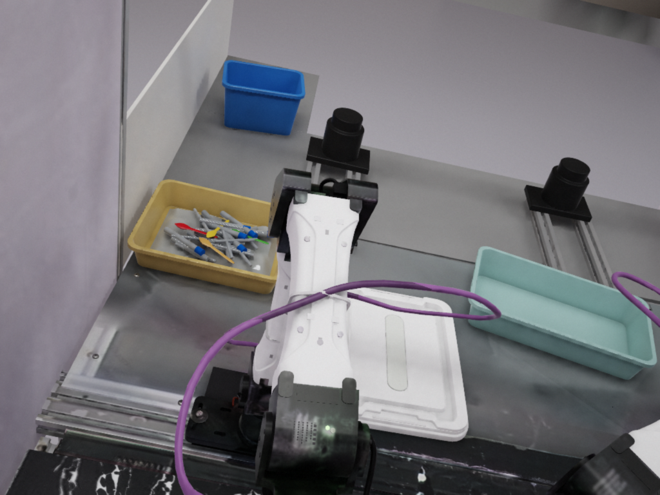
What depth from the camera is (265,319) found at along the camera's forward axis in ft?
1.857

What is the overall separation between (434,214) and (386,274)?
263 millimetres

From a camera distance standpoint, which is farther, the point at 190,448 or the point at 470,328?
the point at 470,328

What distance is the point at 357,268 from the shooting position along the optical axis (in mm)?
1294

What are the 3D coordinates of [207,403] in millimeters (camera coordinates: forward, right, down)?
(957, -171, 218)

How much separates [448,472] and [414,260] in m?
0.479

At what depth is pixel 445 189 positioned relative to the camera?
5.210 ft

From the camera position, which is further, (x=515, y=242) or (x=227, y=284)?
(x=515, y=242)

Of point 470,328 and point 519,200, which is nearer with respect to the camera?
point 470,328

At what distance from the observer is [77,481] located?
2.788 feet

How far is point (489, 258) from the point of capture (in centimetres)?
133.1

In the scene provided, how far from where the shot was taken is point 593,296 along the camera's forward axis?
4.305ft

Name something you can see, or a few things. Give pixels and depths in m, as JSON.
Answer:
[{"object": "blue tub", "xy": [263, 102], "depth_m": 1.566}]

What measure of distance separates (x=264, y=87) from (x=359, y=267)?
60.8 centimetres

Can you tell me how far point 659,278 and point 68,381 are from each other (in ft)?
3.926

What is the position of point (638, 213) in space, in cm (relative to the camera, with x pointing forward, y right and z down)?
(168.7, 75.8, -8.5)

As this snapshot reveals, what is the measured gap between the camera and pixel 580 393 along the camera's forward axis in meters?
1.151

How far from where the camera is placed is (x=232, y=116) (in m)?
1.589
